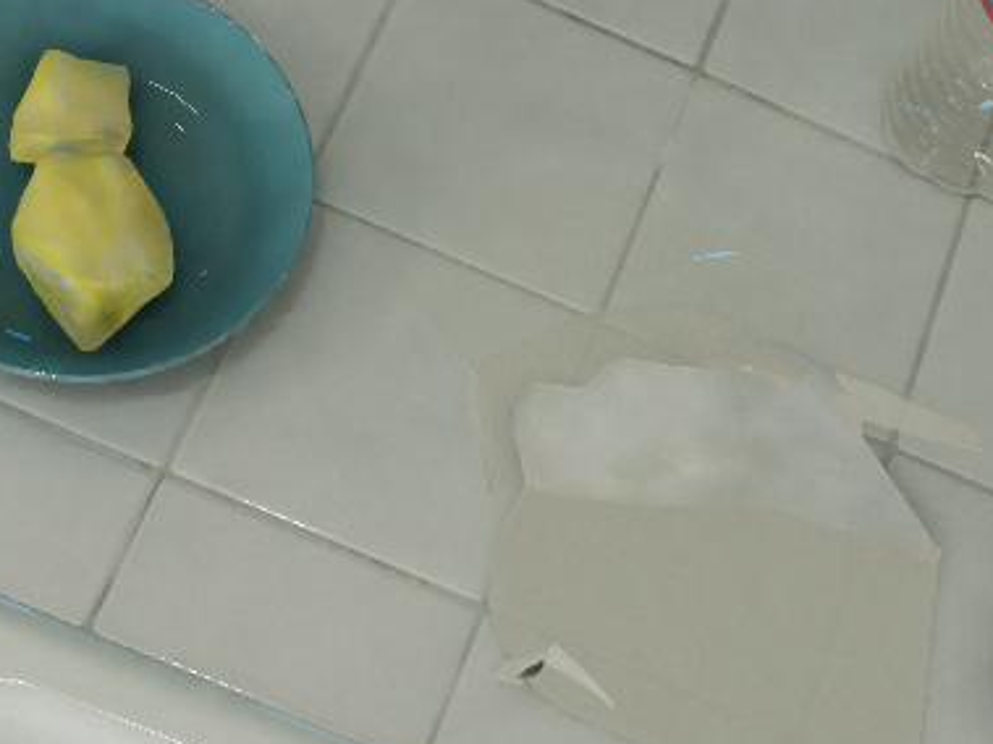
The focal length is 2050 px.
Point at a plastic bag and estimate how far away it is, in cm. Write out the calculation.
Location: (753, 554)
Edge pixels: (495, 543), (935, 588)
Size in the image = sqrt((935 - 495)^2 + (588 - 543)^2) = 442 px
Real size: about 15.2 cm
Distance = focal length * real size / size in the image = 2050 * 15.2 / 442 = 70.5 cm
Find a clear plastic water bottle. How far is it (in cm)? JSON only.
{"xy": [955, 82], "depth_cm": 70.3}
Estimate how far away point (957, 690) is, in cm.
68.8
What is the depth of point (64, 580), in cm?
63.7
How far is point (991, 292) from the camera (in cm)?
74.9
